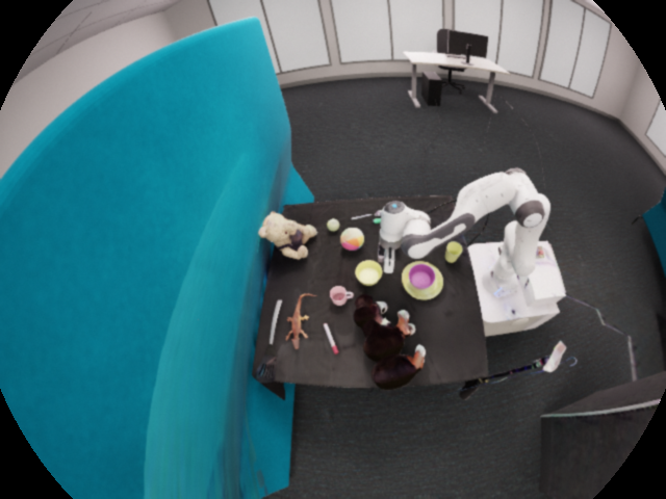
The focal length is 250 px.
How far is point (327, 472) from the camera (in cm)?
104.1
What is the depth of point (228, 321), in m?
0.746
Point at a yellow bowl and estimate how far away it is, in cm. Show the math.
Position in the image: (373, 271)
Endpoints: (360, 281), (378, 263)
Size in the image = √((378 - 360)² + (281 - 263)²) = 25 px
True size ≈ 11.5 cm
Distance = focal length · true size / size in the image = 250 · 11.5 / 25 = 115.0 cm
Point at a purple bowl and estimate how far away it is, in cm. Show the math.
Position in the image: (418, 281)
Endpoints: (421, 264), (421, 290)
Size in the image = 290 - 264 = 26 px
True size ≈ 11.6 cm
Distance = focal length · true size / size in the image = 250 · 11.6 / 26 = 111.5 cm
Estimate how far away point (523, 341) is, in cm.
125.8
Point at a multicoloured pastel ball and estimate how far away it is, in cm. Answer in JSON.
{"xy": [353, 240], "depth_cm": 113.4}
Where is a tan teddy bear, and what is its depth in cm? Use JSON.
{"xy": [295, 239], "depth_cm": 115.8}
